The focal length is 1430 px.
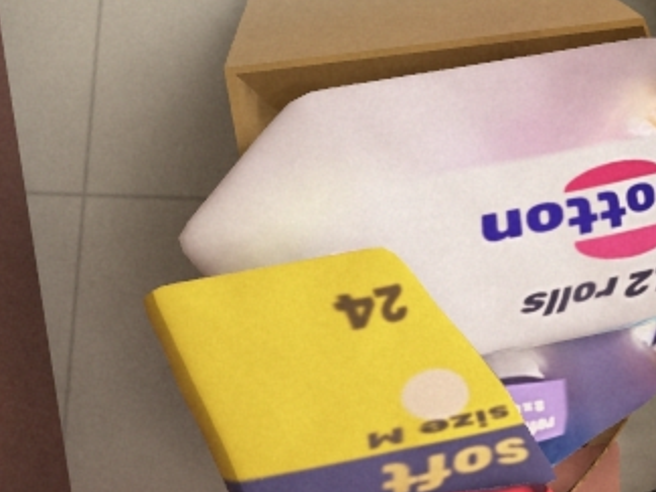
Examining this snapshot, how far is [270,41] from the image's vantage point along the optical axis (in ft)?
3.500

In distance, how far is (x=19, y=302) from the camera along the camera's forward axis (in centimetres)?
135.9

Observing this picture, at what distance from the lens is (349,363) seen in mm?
835

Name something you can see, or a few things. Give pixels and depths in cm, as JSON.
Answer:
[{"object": "yellow wrapped pack", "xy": [331, 377], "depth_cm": 83.6}]

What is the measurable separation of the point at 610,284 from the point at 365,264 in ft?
0.546

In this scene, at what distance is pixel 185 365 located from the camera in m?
0.858

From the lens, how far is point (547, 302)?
2.976 feet

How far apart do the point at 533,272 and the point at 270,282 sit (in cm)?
17.3

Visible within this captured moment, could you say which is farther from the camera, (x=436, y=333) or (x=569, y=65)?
(x=569, y=65)

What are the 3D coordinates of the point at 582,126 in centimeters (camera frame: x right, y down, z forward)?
(16.3, -7.7, 92.2)

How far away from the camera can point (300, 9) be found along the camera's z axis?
3.789 feet

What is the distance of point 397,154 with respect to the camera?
934 mm

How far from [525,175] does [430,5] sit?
240mm

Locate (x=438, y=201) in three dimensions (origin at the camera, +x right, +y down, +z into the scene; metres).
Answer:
(0.071, -0.029, 0.923)

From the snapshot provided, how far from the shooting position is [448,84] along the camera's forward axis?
0.953 m

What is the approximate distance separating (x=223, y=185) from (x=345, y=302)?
0.168 m

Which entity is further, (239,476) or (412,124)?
(412,124)
